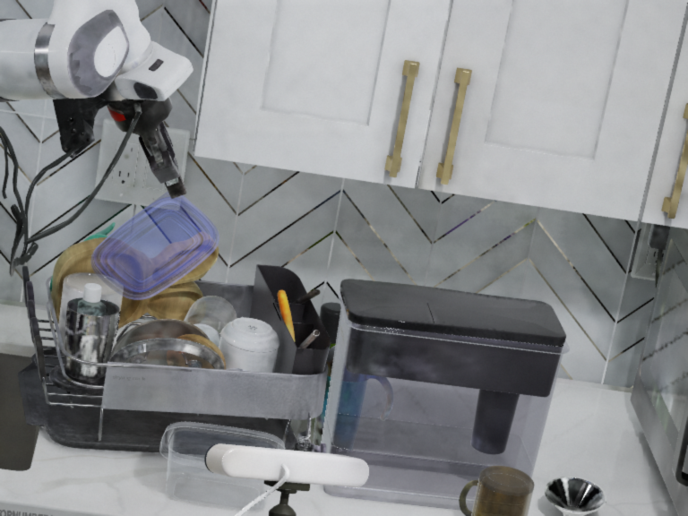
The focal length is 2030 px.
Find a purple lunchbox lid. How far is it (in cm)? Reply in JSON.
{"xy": [123, 261], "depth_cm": 266.9}
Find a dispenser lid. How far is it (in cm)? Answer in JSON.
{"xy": [474, 313], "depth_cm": 260.1}
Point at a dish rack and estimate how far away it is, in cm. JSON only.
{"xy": [146, 384], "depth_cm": 260.5}
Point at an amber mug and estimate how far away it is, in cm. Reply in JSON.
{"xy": [493, 494], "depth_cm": 253.5}
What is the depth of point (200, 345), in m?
2.606
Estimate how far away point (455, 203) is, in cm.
303.5
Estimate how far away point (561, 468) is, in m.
2.830
